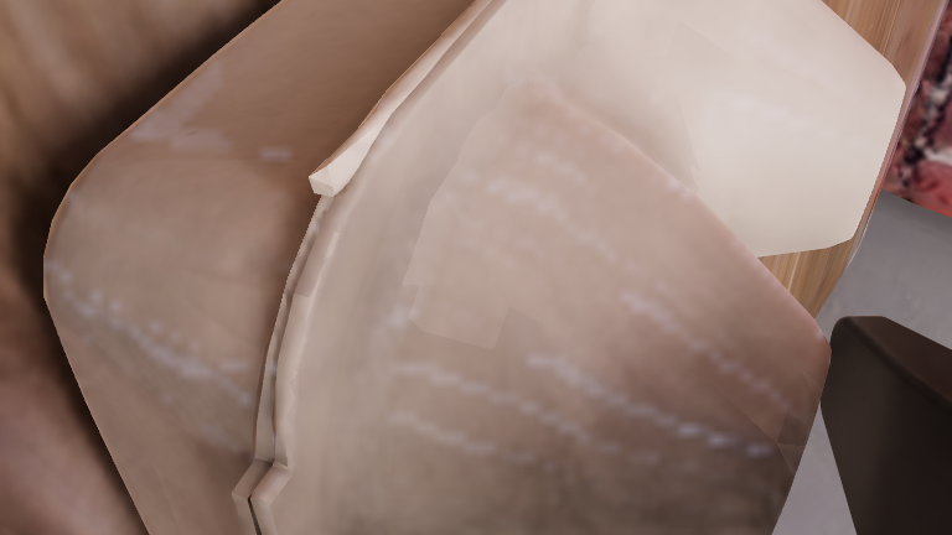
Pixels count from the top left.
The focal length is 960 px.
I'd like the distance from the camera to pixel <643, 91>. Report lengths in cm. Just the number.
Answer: 9.9
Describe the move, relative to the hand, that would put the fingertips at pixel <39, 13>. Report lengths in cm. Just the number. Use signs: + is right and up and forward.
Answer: (-3.5, +2.9, +2.1)
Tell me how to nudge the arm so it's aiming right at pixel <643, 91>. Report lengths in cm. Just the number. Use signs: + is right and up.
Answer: (+2.7, +2.1)
